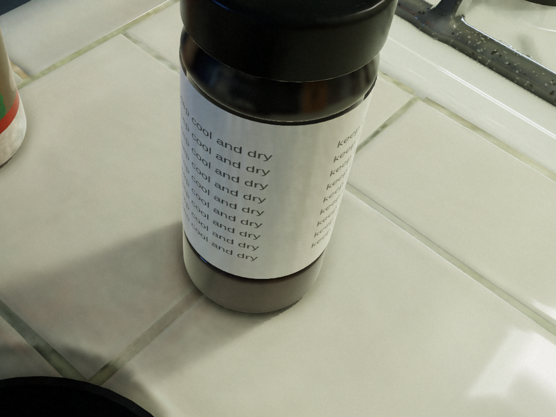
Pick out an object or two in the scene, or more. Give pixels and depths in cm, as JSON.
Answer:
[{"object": "burner grate", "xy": [435, 22], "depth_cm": 30.2}]

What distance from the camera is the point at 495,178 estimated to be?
24.6 cm

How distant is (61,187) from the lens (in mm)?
222

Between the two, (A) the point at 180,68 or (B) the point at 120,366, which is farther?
(B) the point at 120,366

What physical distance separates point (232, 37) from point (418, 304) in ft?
0.392

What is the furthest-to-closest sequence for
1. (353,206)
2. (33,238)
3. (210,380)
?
(353,206), (33,238), (210,380)

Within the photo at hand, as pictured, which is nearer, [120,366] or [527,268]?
[120,366]

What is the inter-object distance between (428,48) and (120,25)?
0.136m

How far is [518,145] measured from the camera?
0.862 ft

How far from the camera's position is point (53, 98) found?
9.74 inches

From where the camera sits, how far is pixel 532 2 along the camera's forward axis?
36.9 centimetres

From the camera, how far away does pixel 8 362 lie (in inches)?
7.22

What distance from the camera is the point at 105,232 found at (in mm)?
213

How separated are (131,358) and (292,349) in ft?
0.153

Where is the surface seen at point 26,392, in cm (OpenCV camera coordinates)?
(-5.9, 4.3, 15.4)

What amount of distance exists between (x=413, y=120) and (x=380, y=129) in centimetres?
1.5

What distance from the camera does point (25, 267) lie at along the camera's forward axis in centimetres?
20.2

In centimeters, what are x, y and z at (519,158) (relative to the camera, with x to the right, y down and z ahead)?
(9.2, -1.9, 25.5)
